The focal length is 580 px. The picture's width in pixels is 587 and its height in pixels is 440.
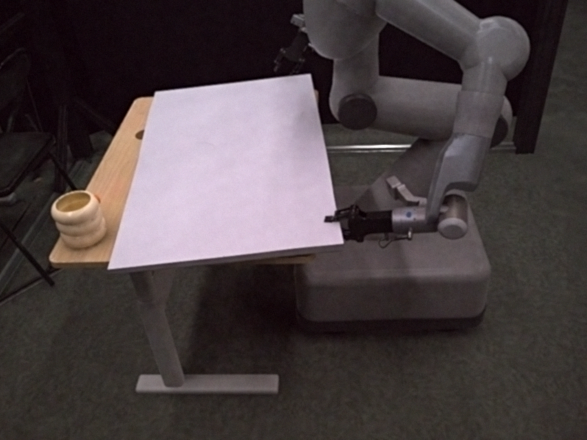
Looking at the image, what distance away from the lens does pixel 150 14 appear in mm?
2483

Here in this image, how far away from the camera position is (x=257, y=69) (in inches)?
101.31

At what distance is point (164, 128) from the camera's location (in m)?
1.64

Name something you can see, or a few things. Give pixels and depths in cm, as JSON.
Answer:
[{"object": "cream ribbed cup", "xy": [79, 223], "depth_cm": 125.5}, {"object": "white board", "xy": [261, 197], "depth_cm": 134.8}]

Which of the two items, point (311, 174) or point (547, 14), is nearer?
point (311, 174)

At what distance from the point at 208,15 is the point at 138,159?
115.6 cm

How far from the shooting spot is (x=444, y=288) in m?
1.65

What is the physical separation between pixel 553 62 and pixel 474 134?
143.8 cm

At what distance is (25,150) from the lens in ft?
6.74

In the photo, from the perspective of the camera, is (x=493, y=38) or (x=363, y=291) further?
(x=363, y=291)

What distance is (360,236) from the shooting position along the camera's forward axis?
1255 mm

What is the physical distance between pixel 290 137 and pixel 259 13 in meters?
1.14

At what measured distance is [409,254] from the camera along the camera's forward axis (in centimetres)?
170.0

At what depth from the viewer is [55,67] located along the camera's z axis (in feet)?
8.09

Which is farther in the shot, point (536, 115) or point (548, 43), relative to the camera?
point (536, 115)

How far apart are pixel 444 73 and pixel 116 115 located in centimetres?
159.2

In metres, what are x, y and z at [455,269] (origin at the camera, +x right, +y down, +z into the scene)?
(0.459, 0.139, 1.641)

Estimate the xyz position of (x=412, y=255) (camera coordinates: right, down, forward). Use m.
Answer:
(0.348, 0.104, 1.696)
